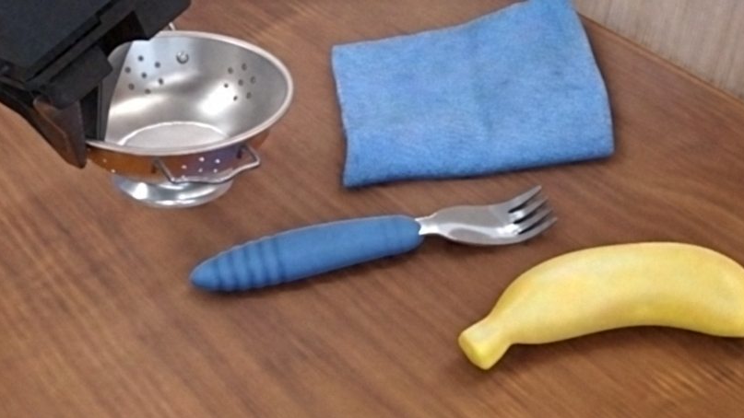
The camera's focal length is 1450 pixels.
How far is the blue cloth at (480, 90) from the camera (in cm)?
62.2
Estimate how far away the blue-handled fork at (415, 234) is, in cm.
55.8
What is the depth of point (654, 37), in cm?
64.8
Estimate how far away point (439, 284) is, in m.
0.546
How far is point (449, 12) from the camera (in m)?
0.693
